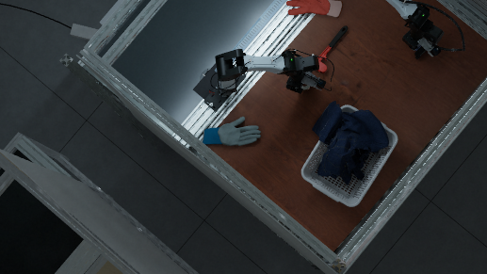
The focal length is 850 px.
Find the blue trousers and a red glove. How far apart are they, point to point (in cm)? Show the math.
Blue trousers: at (340, 133), depth: about 334.8 cm
Red glove: at (312, 3), depth: about 350.7 cm
Difference across the image: about 55.9 cm
Depth difference = 350.7 - 334.8 = 15.9 cm
Distance = sqrt(difference across the image^2 + depth difference^2) = sqrt(55.9^2 + 15.9^2) = 58.1 cm
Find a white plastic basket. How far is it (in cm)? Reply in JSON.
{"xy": [305, 173], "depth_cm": 338.6}
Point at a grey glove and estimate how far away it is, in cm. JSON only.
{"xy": [209, 137], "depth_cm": 349.9}
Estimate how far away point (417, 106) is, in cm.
346.2
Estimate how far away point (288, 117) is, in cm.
349.5
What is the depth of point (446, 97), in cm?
345.6
